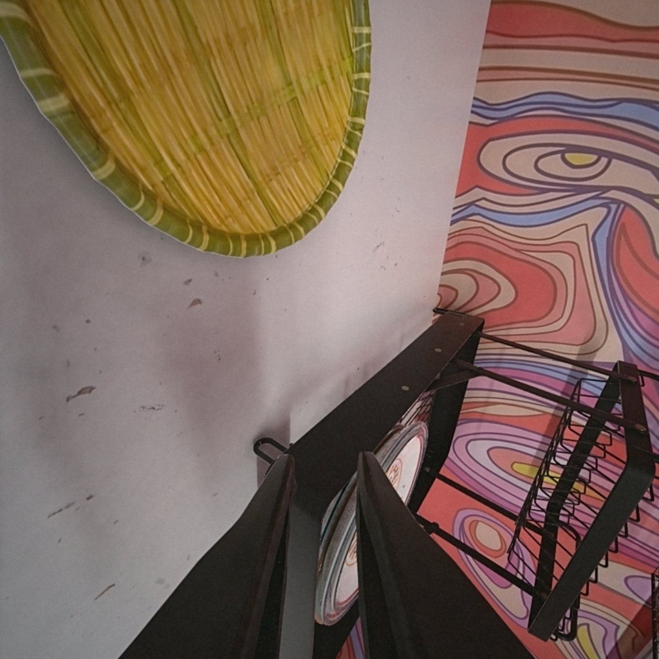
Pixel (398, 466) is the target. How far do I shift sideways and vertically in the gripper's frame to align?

7.7 centimetres to the right, 20.8 centimetres down

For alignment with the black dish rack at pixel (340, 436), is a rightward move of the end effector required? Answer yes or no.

yes

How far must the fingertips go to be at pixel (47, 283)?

12.1 centimetres

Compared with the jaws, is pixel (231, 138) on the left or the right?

left

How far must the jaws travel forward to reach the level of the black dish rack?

11.4 centimetres

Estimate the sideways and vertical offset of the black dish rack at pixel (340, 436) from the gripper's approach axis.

1.0 centimetres to the right, 9.8 centimetres down

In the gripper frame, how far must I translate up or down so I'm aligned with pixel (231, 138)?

10.2 centimetres up

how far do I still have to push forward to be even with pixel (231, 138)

10.3 centimetres

